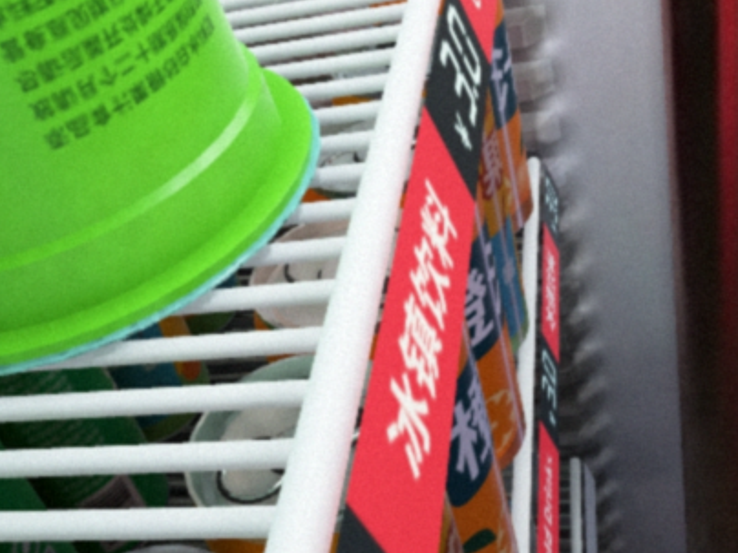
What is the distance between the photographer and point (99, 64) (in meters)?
0.131

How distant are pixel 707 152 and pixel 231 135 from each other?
0.433 m

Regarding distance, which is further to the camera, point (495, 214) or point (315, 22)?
point (495, 214)

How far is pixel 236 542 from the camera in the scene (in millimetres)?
202

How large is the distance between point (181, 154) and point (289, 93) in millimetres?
40

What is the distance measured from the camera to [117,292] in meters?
0.143

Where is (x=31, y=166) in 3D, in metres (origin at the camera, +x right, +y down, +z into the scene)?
(-0.045, -0.015, 0.132)

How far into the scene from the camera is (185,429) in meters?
0.425

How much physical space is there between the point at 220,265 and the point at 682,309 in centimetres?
52.7

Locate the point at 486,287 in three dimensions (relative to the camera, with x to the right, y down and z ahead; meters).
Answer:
(0.038, 0.004, 0.317)

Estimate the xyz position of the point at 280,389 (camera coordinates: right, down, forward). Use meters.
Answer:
(-0.011, 0.015, 0.127)

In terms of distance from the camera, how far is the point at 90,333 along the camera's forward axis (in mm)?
139

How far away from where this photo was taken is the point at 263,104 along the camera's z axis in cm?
16.1

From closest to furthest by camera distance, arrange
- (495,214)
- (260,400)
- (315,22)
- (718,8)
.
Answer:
(260,400)
(315,22)
(495,214)
(718,8)

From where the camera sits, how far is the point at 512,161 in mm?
446

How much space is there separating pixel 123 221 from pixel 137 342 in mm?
17

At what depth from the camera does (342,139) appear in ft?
0.565

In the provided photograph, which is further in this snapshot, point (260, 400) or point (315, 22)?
point (315, 22)

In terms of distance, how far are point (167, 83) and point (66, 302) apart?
3.5 centimetres

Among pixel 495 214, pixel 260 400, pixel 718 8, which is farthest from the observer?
pixel 718 8

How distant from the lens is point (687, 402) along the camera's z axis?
0.676m

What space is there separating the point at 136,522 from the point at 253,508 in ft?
0.047

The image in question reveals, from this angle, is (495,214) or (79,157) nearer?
(79,157)
